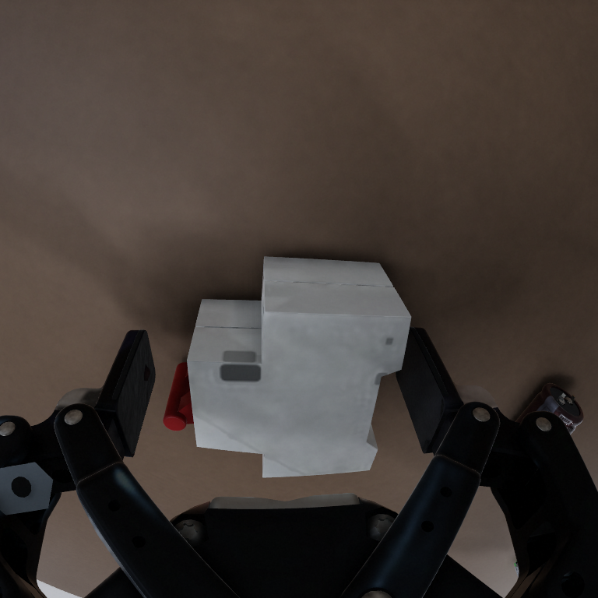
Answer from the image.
Prompt: Between the point at (463, 85) and the point at (385, 118), which sits closer to the tool tip? Format: JSON
Response: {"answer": "point at (385, 118)"}

Prompt: Lateral offset direction of the point at (60, 22) relative to the TCP: left or right? Format: JSON
Response: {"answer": "left"}

